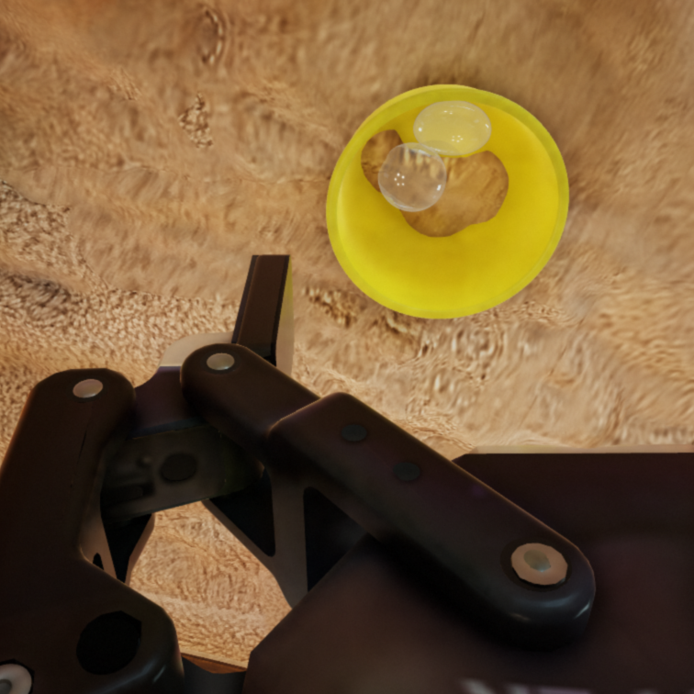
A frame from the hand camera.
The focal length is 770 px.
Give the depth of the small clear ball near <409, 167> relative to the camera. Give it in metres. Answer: 0.209 m
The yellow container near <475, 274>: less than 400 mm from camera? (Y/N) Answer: Y
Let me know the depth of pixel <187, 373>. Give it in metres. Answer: 0.112 m
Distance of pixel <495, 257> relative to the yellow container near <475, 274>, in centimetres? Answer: 0.7 cm
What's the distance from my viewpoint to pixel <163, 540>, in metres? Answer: 0.295 m
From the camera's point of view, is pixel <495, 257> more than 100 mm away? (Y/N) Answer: Y
